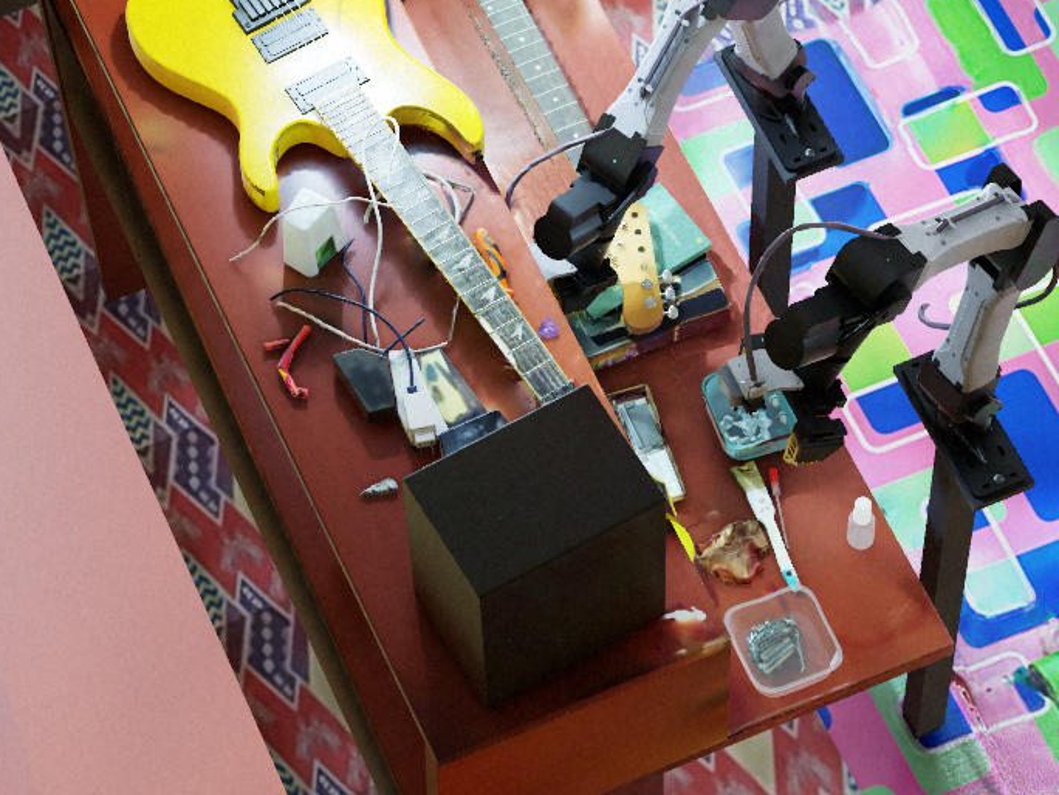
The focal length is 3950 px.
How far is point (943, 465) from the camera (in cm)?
473.7
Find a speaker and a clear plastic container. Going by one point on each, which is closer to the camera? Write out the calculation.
Speaker: at (545, 563), depth ≈ 401.1 cm
Clear plastic container: at (818, 640), depth ≈ 453.7 cm
Comparison: 401.1 < 453.7
Closer: speaker
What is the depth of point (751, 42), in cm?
468.7
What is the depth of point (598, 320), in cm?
474.3
